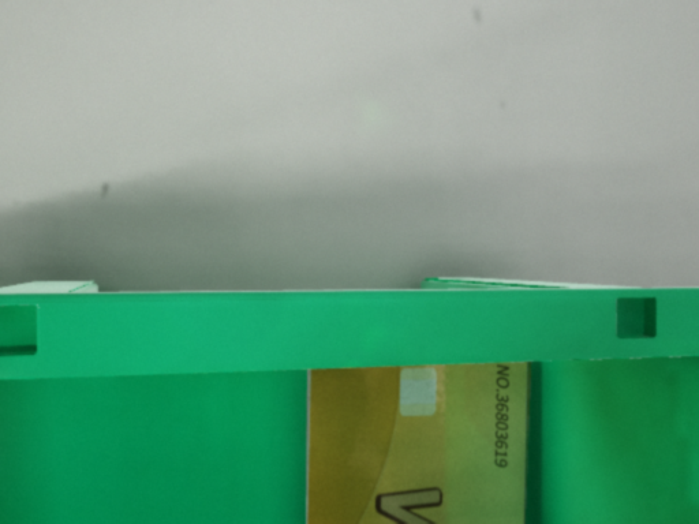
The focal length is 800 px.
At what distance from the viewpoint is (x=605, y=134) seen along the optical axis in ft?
0.686

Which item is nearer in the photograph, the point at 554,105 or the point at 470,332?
the point at 470,332

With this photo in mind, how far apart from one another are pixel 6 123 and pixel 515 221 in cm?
12.2

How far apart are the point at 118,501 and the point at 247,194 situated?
7.4 centimetres

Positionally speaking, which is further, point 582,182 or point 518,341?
point 582,182

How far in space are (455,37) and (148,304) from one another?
0.409 ft

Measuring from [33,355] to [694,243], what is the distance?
177 mm

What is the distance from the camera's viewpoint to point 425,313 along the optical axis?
11.3 cm

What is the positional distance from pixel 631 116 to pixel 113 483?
0.157 metres

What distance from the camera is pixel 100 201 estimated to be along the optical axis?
0.582 ft

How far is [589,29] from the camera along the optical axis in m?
0.208

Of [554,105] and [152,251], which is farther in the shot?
[554,105]

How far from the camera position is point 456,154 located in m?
0.199

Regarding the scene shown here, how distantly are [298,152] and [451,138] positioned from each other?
0.127 feet

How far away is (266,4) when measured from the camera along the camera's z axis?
187mm

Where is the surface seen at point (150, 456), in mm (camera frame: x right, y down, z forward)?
(-44, 43, 177)

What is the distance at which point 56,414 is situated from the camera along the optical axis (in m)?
0.172

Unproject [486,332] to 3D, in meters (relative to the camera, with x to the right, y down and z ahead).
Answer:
(0.020, 0.010, 0.115)

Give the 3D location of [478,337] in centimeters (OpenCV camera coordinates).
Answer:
(1.9, 1.1, 11.5)

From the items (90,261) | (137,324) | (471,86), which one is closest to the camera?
(137,324)

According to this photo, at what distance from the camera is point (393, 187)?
19.5 cm

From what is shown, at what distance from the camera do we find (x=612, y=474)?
0.558 ft

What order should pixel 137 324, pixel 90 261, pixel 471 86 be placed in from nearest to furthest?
pixel 137 324
pixel 90 261
pixel 471 86
